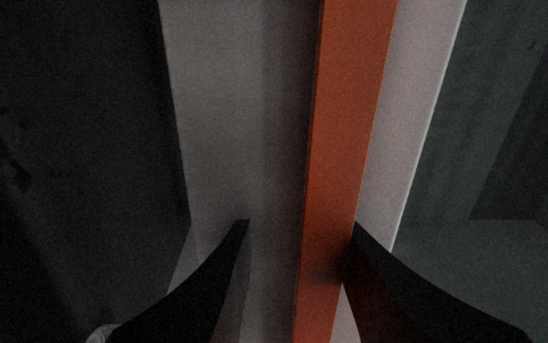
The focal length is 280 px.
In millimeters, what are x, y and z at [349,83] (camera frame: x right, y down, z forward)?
(21, -24, 76)

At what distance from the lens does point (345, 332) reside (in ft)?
0.571

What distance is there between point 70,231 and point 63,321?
0.118 meters

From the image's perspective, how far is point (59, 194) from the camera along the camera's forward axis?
0.364 metres

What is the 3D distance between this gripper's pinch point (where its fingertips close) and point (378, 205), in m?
0.041

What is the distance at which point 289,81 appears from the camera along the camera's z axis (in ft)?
0.329

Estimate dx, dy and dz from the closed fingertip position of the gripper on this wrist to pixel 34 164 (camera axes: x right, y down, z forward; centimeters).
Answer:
(-28.7, -3.8, 19.9)

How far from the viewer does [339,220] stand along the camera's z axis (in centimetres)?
10.0

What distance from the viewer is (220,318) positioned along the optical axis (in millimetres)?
65

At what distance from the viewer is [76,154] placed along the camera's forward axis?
1.299 ft

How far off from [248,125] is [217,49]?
2.9cm

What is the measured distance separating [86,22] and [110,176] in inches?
9.39

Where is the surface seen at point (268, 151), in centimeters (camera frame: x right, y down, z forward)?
(-0.2, -0.8, 11.3)

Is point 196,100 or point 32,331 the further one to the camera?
point 32,331

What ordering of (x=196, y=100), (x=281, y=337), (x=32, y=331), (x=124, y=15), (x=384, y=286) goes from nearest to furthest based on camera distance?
(x=384, y=286) → (x=196, y=100) → (x=281, y=337) → (x=32, y=331) → (x=124, y=15)

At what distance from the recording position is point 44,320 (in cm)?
34.0

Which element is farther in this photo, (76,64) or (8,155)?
(76,64)

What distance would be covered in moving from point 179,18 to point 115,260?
52.5 centimetres

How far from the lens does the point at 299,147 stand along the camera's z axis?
0.370 feet

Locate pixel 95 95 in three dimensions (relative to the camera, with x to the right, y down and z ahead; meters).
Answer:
(-0.280, -0.119, 0.439)

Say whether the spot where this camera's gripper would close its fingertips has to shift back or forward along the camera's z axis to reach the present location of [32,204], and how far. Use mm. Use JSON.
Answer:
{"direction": "forward", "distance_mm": 195}

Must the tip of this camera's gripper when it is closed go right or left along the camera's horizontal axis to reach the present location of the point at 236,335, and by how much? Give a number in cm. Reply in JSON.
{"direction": "left", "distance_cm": 2.2}

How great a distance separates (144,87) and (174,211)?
1.201ft

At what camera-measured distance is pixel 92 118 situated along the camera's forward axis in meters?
0.433

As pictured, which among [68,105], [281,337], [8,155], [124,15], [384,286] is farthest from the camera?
[124,15]

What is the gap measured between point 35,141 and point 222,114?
13.34 inches
